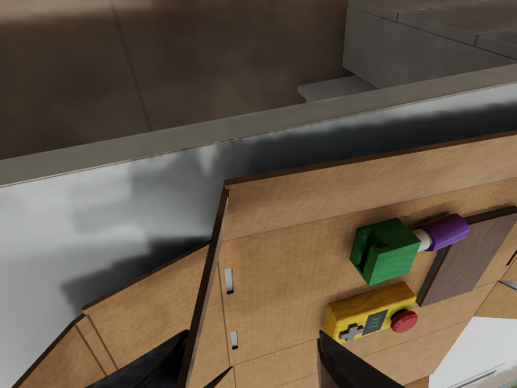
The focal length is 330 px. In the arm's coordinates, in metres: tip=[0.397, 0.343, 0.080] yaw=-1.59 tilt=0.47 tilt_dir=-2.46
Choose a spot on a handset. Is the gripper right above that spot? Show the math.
Handset: at (372, 307)
Where the gripper would land: (222, 240)
Gap right in the picture ~ 0.108 m
Gap up in the picture ~ -0.097 m
Picture right, in the arm's axes = (cos(yaw), sin(yaw)) = (cos(-1.59), sin(-1.59)) = (-0.019, -1.000)
Picture up, in the arm's axes = (-sin(yaw), cos(yaw)) = (1.000, -0.019)
Move = gap right * picture right + gap up * picture up = 0.108 * (-0.019, -1.000) + (-0.097) * (1.000, -0.019) = (-0.099, -0.106) m
Goal = tip + move = (0.397, 0.343) + (-0.099, -0.106) = (0.298, 0.237) m
Distance to move = sqrt((-0.099)**2 + (-0.106)**2) = 0.145 m
Lined up (within 0.02 m)? 0.145 >= 0.02, so no
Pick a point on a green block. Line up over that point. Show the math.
Green block: at (384, 260)
Where the gripper would land: (222, 240)
Gap right in the picture ~ 0.094 m
Gap up in the picture ~ -0.028 m
Picture right, in the arm's axes = (cos(yaw), sin(yaw)) = (cos(-1.59), sin(-1.59)) = (-0.019, -1.000)
Picture up, in the arm's axes = (-sin(yaw), cos(yaw)) = (1.000, -0.019)
Move = gap right * picture right + gap up * picture up = 0.094 * (-0.019, -1.000) + (-0.028) * (1.000, -0.019) = (-0.030, -0.093) m
Goal = tip + move = (0.397, 0.343) + (-0.030, -0.093) = (0.367, 0.250) m
Distance to move = sqrt((-0.030)**2 + (-0.093)**2) = 0.098 m
Lined up before the move (within 0.02 m)? 0.098 >= 0.02, so no
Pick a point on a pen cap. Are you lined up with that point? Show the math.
Pen cap: at (451, 224)
Where the gripper would land: (222, 240)
Gap right in the picture ~ 0.154 m
Gap up in the picture ~ -0.026 m (measured in the arm's xy plane; from this camera angle, the point appears above the landing spot)
Picture right, in the arm's axes = (cos(yaw), sin(yaw)) = (cos(-1.59), sin(-1.59)) = (-0.019, -1.000)
Picture up, in the arm's axes = (-sin(yaw), cos(yaw)) = (1.000, -0.019)
Move = gap right * picture right + gap up * picture up = 0.154 * (-0.019, -1.000) + (-0.026) * (1.000, -0.019) = (-0.029, -0.154) m
Goal = tip + move = (0.397, 0.343) + (-0.029, -0.154) = (0.368, 0.189) m
Distance to move = sqrt((-0.029)**2 + (-0.154)**2) = 0.157 m
Lined up (within 0.02 m)? 0.157 >= 0.02, so no
